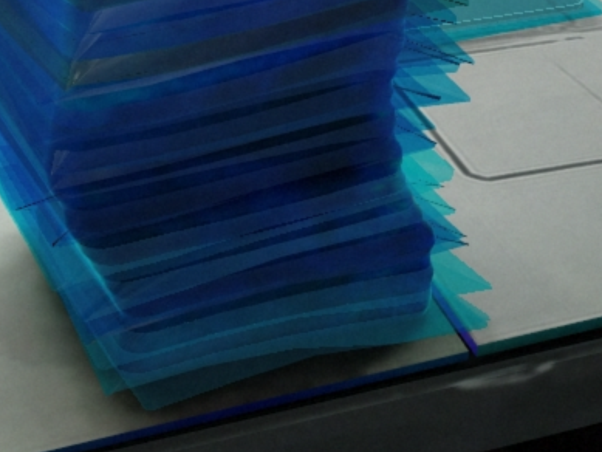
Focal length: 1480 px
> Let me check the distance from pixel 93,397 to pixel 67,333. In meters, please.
0.038 m
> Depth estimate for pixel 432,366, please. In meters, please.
0.515 m
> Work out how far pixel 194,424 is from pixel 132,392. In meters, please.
0.025 m
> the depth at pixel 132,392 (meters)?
0.495 m
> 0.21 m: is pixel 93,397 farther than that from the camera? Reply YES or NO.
YES
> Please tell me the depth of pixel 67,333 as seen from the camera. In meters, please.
0.522 m
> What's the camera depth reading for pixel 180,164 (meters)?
0.460 m
